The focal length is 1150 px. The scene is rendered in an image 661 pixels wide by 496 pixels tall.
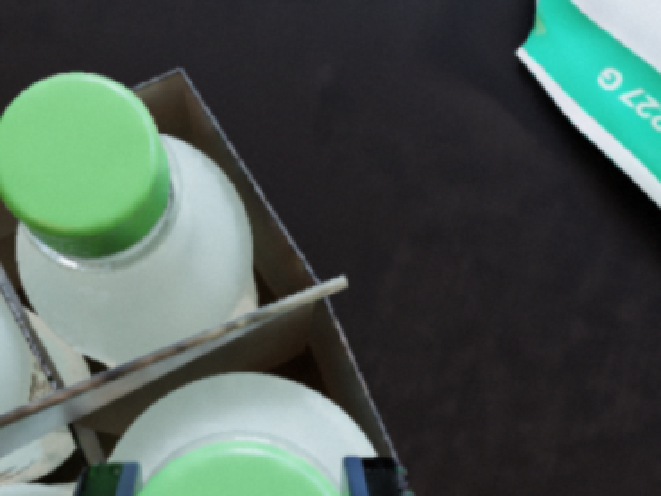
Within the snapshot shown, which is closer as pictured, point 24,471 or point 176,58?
point 24,471

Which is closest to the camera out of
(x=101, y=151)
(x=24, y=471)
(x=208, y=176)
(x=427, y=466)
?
(x=101, y=151)

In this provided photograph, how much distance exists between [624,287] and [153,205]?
200 millimetres

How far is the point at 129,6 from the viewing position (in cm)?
34.9

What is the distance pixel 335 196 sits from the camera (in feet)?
1.119

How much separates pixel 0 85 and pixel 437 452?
0.169 m

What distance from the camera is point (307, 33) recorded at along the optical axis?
350mm

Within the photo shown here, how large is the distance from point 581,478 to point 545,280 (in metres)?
0.058

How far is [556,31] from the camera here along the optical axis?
0.348 m

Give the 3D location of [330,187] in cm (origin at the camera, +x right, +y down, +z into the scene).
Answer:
(0.0, -1.8, 34.1)

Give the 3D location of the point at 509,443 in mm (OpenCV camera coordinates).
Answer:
(51, 56, 329)

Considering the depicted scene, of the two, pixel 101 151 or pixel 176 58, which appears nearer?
pixel 101 151

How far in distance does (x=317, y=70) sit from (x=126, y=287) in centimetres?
15.6

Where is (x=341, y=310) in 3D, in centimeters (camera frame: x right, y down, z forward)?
(0.3, 1.8, 33.4)

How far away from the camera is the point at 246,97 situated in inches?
13.60

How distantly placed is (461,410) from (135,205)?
18.5cm

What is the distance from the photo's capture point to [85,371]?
1.013 feet

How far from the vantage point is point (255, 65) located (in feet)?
1.140

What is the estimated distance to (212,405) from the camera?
0.174 m

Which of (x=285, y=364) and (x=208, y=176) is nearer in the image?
(x=208, y=176)

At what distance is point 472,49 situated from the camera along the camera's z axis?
0.351m

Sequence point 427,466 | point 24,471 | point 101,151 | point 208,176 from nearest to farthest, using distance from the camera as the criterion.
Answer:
point 101,151 < point 208,176 < point 24,471 < point 427,466

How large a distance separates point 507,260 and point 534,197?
20mm
